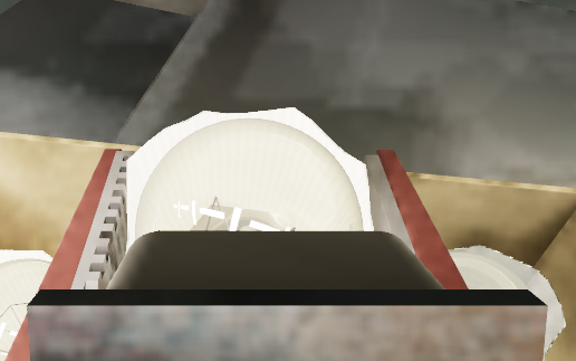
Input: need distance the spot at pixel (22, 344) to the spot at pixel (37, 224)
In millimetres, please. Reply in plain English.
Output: Around 191 mm.
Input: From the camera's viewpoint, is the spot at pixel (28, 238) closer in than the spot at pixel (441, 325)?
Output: no
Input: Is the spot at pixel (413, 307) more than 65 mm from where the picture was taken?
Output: no
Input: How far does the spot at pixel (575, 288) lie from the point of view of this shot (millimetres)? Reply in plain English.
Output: The spot at pixel (575, 288) sits about 199 mm away.
